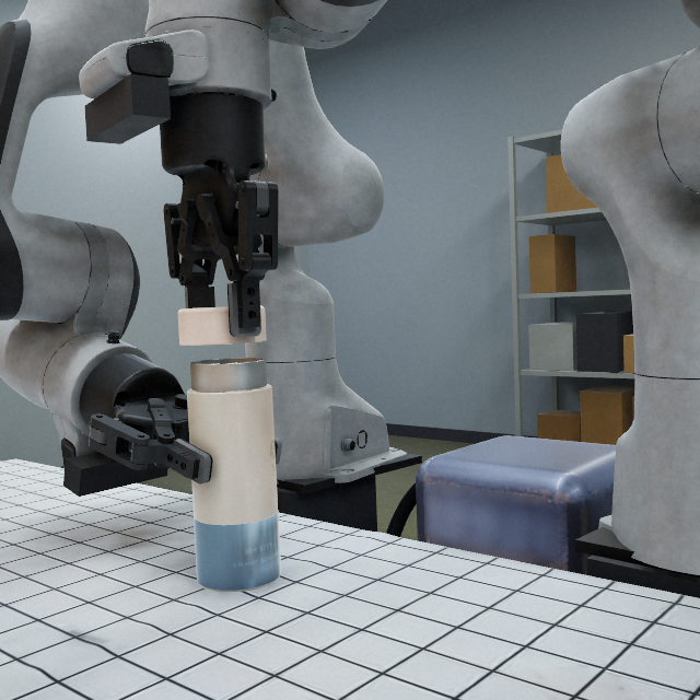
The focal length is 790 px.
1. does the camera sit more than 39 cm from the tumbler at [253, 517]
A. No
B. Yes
B
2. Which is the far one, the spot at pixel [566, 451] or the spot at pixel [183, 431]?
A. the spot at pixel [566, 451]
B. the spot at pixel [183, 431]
A
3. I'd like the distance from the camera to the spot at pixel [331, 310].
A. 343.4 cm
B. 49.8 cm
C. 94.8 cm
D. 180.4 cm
C
